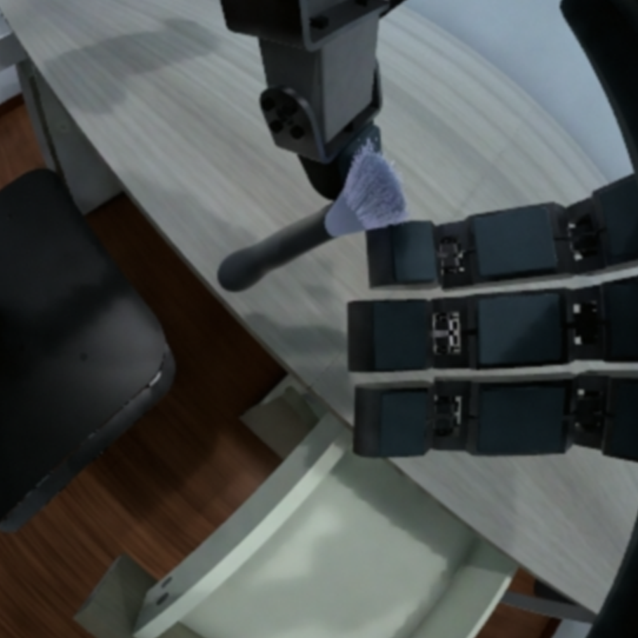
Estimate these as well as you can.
Which one is closer up, the brush at (378, 209) or the grey desk panel at (46, 136)? Tell me briefly.
=> Closer: the brush
Which one is closer up, the spot at pixel (372, 56) or the spot at pixel (225, 152)? Tell me briefly.
=> Closer: the spot at pixel (372, 56)
Which one is closer up, the spot at pixel (416, 520) or the spot at pixel (179, 221)? Tell me briefly.
=> Closer: the spot at pixel (179, 221)
Which one is closer up, the spot at pixel (117, 423) or the spot at pixel (103, 40)? Tell me briefly.
=> Closer: the spot at pixel (103, 40)
